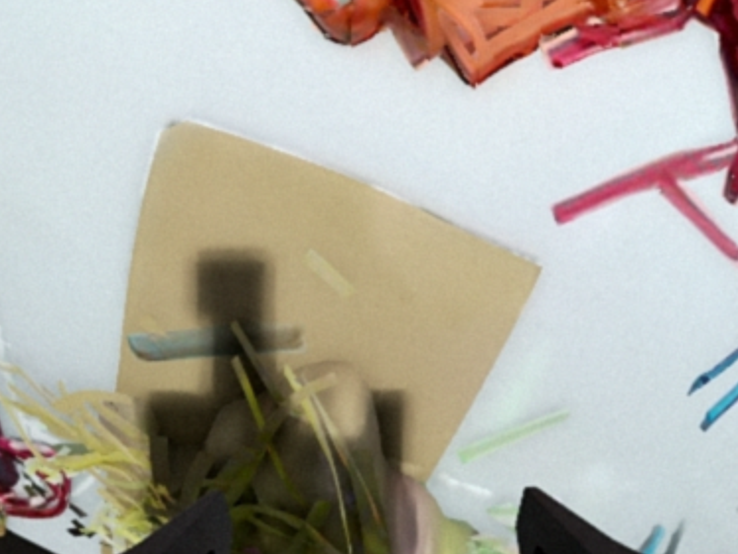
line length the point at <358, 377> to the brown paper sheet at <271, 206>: 8.5 centimetres
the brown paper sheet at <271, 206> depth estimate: 19.0 centimetres
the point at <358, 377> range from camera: 21.0 centimetres
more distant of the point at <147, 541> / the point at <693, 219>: The point at <693, 219>
